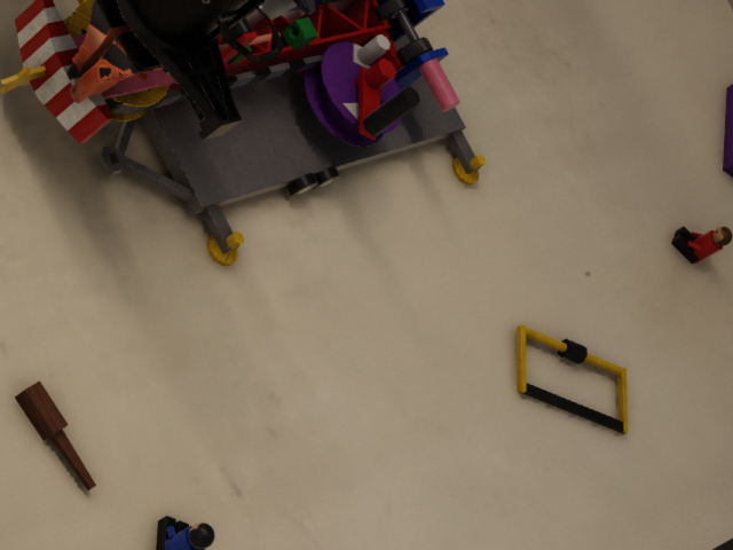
Are the camera and the dark brown wooden peg at (34, 411) separated by more than 2.2 metres? No
Are the camera and the point at (452, 197) separated by more than 4 metres? No
Are the camera and the black handle at (367, 85) separated by more than 2 metres? No
Are the camera and the point at (473, 169) separated by more than 1 metre? Yes
Are the camera and the point at (720, 154) separated by more than 4 metres? No
Are the camera and the point at (599, 215) separated by more than 3.5 metres? No
What's the distance from my viewpoint to the point at (101, 163)? 1.58 metres
distance camera the point at (156, 513) 1.49 metres
